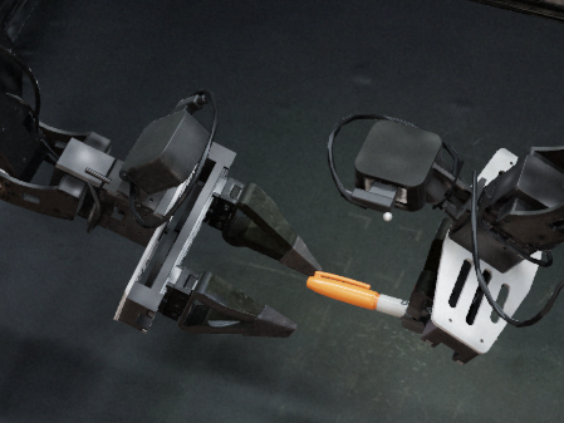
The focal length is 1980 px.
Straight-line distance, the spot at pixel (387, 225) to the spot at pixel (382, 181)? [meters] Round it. 0.3 m
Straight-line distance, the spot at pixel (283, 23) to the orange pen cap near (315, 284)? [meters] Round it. 0.4 m
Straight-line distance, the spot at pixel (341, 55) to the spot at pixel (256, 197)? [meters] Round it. 0.3 m
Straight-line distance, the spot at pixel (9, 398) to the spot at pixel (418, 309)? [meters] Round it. 0.3 m
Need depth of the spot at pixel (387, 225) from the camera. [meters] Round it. 1.6 m
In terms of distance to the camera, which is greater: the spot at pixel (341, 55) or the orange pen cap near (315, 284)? the spot at pixel (341, 55)
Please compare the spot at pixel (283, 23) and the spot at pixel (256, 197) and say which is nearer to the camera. the spot at pixel (256, 197)
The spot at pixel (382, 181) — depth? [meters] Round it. 1.2 m
